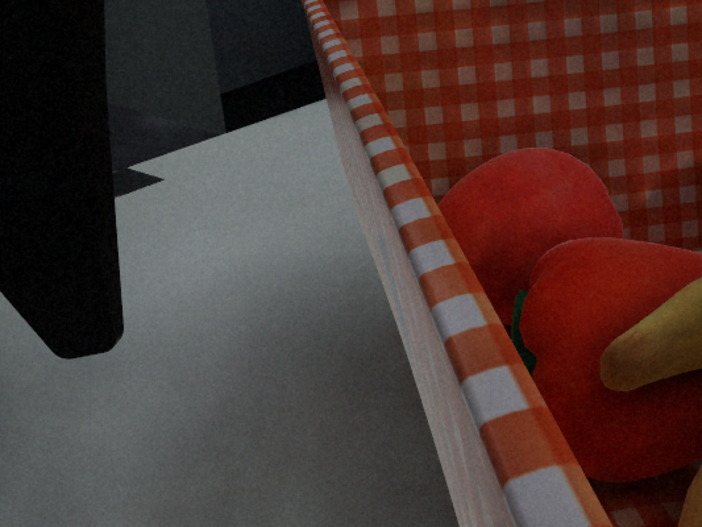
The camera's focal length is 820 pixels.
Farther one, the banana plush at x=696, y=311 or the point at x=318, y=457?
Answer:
the point at x=318, y=457
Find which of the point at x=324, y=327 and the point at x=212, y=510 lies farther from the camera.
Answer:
Looks like the point at x=324, y=327.
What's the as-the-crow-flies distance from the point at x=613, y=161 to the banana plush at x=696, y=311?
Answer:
Around 5.1 inches, point to point.
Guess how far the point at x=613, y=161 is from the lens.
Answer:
The camera is 9.8 inches from the point at x=613, y=161.
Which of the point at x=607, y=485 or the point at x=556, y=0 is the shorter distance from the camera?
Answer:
The nearer one is the point at x=607, y=485.
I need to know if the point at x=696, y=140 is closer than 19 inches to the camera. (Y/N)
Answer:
Y
